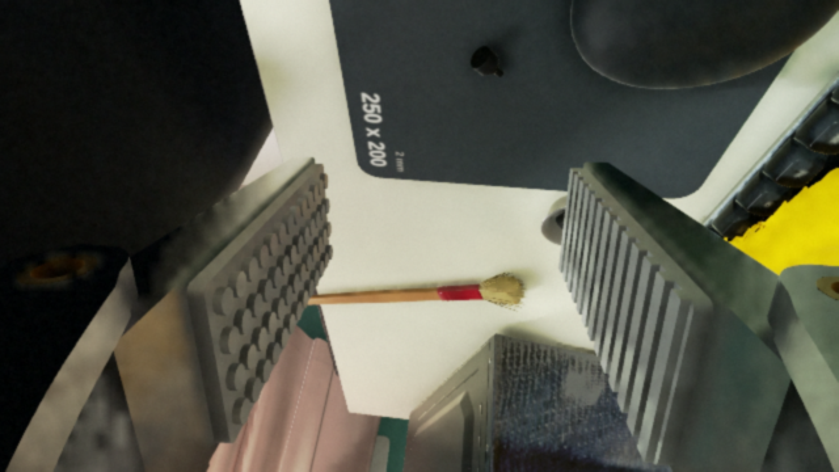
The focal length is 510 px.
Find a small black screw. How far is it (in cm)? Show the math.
Location: (481, 63)
Endpoints: (473, 52), (503, 74)
Size in the image = √((503 − 473)² + (74 − 52)²) = 37 px
Physical size ≈ 1.7 cm
Distance from the camera = focal length × physical size ÷ size in the image = 510 × 1.7 ÷ 37 = 23.4 cm
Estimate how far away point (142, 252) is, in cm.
5.9
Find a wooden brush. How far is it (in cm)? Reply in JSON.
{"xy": [505, 283], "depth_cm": 38.8}
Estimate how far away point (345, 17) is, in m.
0.22
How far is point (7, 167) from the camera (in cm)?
19.3
